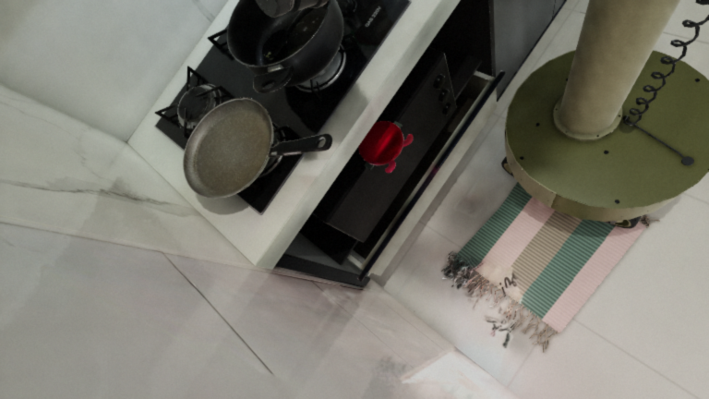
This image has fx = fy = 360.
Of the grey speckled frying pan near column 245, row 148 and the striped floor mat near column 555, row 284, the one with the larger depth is the striped floor mat.
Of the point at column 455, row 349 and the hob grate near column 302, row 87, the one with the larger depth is the point at column 455, row 349.
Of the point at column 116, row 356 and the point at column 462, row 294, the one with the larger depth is the point at column 462, row 294.
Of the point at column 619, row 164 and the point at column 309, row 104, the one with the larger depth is the point at column 619, row 164.
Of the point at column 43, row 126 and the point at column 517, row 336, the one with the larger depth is the point at column 517, row 336.
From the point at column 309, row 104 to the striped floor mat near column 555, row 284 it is 116.0 centimeters.
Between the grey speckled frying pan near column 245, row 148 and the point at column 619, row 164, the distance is 109.3 centimeters.
